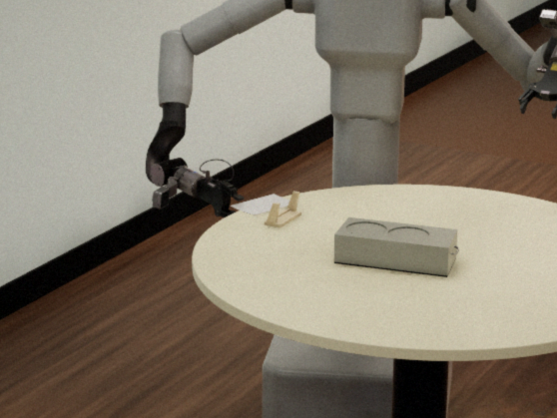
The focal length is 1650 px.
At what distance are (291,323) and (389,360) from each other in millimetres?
1083

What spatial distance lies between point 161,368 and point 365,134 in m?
1.126

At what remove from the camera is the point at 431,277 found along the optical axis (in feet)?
11.462

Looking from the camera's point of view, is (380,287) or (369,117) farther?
(369,117)

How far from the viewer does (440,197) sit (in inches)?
157.79

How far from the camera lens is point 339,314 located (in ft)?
10.814

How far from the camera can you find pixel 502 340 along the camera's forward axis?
125.19 inches

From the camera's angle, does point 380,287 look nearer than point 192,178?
Yes

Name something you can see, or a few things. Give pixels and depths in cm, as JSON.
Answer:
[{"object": "white card", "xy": [261, 204], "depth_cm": 394.3}, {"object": "small wooden holder", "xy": [284, 214], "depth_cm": 384.4}, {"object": "grey box", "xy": [378, 251], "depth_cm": 352.7}]

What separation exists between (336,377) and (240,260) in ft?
2.440

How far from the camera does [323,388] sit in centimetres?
422.3

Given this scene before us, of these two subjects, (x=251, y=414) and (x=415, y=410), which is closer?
(x=415, y=410)

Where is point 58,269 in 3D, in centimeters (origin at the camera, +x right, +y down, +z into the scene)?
(-72.5, 20.1, 544.5)

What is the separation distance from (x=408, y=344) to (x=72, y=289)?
2.472 meters

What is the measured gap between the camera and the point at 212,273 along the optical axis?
3504 mm

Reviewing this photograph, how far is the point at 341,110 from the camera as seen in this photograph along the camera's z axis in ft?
13.573

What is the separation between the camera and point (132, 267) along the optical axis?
5.645m

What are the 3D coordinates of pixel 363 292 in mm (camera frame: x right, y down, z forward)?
(176, 173, 3409)
